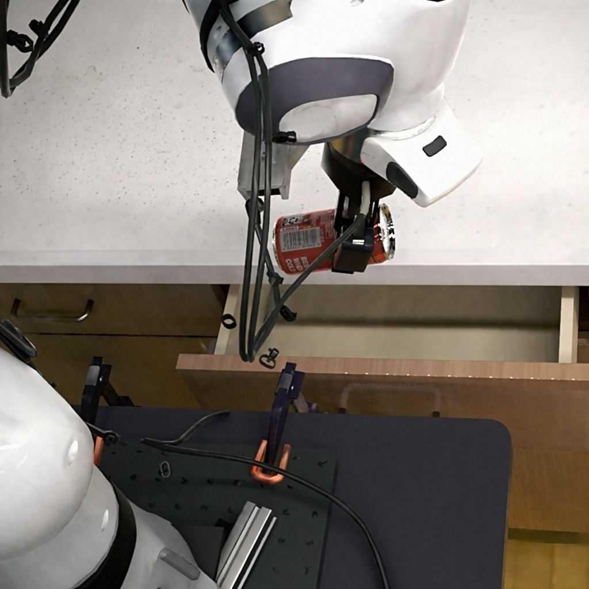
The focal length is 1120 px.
Q: The surface at column 291, row 168 vs the surface at column 370, row 424: is the first one farther from the camera?
A: nope
Q: For this photo, is the surface at column 268, row 479 or the surface at column 12, row 345 closer to the camera?
A: the surface at column 12, row 345
Q: What's the distance between the surface at column 268, row 479 and the surface at column 12, row 345? Spell it out.
A: fifteen inches
